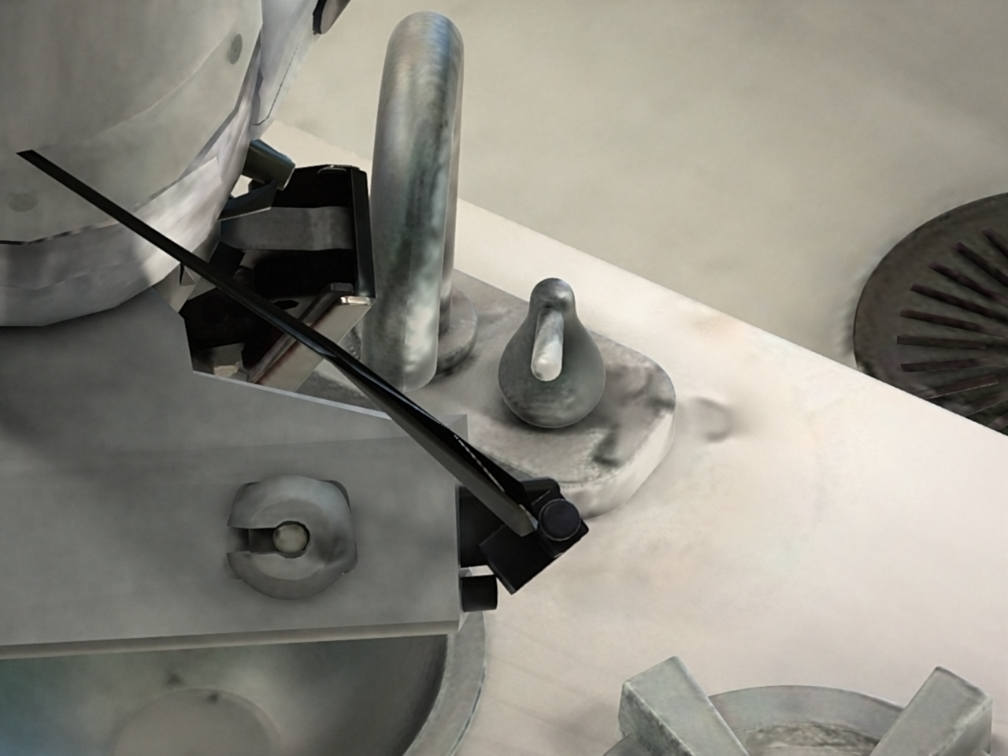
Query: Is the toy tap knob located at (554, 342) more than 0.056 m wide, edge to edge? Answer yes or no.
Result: no
